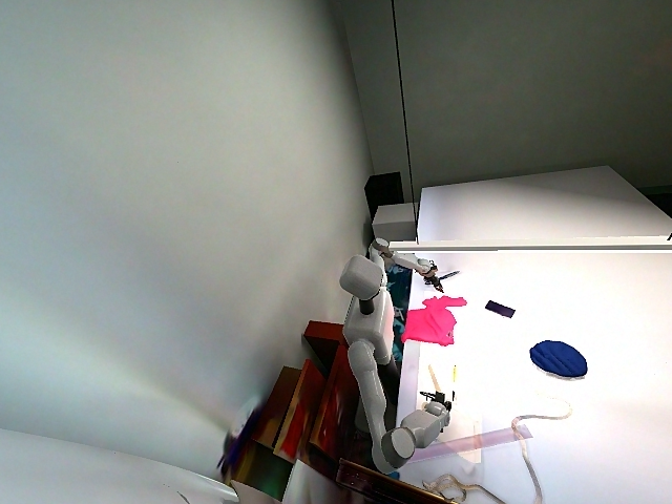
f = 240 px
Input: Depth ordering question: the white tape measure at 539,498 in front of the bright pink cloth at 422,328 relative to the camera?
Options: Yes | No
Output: Yes
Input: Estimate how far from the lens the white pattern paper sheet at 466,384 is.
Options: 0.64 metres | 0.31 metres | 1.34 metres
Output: 1.34 metres
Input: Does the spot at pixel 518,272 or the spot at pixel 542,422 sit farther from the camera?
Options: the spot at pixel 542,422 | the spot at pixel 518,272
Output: the spot at pixel 518,272
